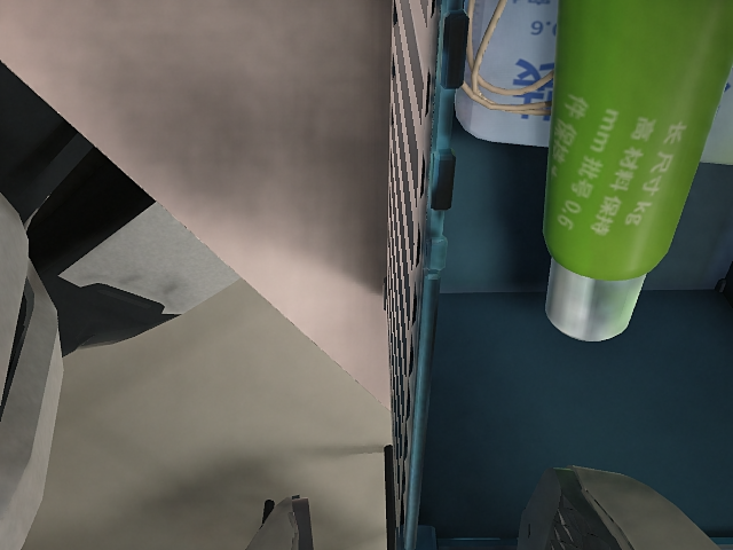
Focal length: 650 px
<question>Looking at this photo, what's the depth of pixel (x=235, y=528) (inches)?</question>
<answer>66.3 inches</answer>
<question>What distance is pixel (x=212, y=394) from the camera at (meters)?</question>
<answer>1.361 meters</answer>
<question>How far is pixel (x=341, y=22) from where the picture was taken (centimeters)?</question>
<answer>15.6 centimeters</answer>
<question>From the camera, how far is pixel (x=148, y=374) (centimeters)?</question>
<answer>132.1 centimeters</answer>
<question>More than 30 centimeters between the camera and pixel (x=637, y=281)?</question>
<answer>no</answer>
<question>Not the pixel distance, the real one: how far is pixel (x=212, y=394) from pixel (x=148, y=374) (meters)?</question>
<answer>0.136 meters</answer>
